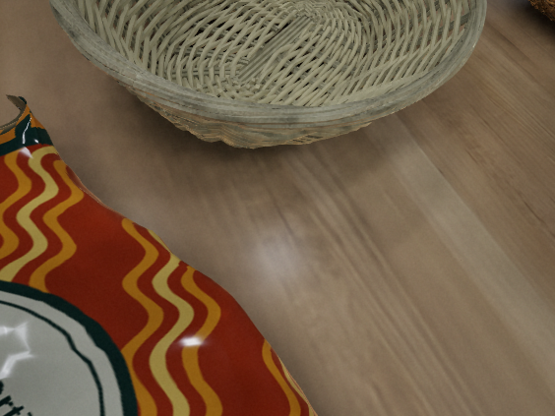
Relative to the camera, pixel column 447, row 76 sits at a depth of 5.4 in.
The distance separating the pale yellow basket at column 181, row 105 and pixel column 447, row 76 is roughly 3.7 in.
Seen from the camera, the pale yellow basket at column 181, row 105 lies at a depth of 4.1 in.
The distance between the lens and pixel column 455, row 361 is 5.4 in.
Comparing pixel column 90, row 43 and pixel column 499, row 327, the smaller distance from the camera belongs to pixel column 90, row 43.
The range from the camera to pixel column 90, row 225 is 3.8 in.
